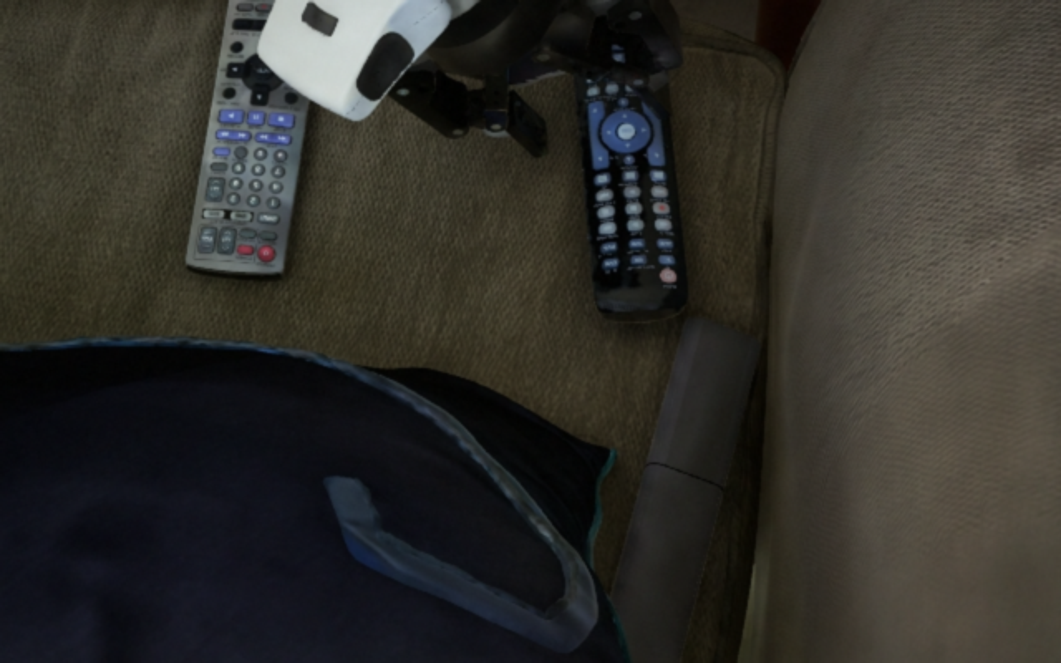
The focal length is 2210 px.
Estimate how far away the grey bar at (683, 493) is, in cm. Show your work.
True span ≈ 4.1 cm
Edge pixels: (639, 482), (721, 503)
Span in pixels = sqrt((721 - 639)^2 + (503 - 482)^2) = 85 px
Depth = focal length * true span / span in pixels = 2210 * 4.1 / 85 = 106.6 cm
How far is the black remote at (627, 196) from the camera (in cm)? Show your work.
True span ≈ 4.7 cm
Edge pixels: (585, 201), (677, 192)
Span in pixels = sqrt((677 - 585)^2 + (201 - 192)^2) = 92 px
Depth = focal length * true span / span in pixels = 2210 * 4.7 / 92 = 112.9 cm
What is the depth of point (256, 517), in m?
0.777
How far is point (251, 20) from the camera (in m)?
1.175
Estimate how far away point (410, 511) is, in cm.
80.9
